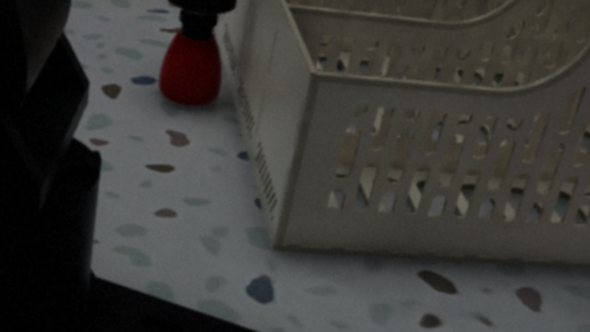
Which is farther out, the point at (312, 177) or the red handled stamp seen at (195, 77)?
red handled stamp seen at (195, 77)
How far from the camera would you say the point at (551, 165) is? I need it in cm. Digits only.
60.4
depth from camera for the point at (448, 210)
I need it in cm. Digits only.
51.0
